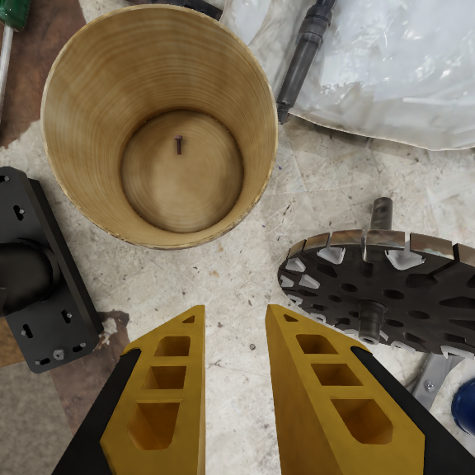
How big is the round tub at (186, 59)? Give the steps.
Actual size ≈ 14.9 cm
Edges: (159, 4), (159, 249)
Size in pixels = 249 - 4 = 245 px
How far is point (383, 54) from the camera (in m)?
0.161
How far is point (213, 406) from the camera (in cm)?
25.2
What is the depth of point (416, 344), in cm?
18.5
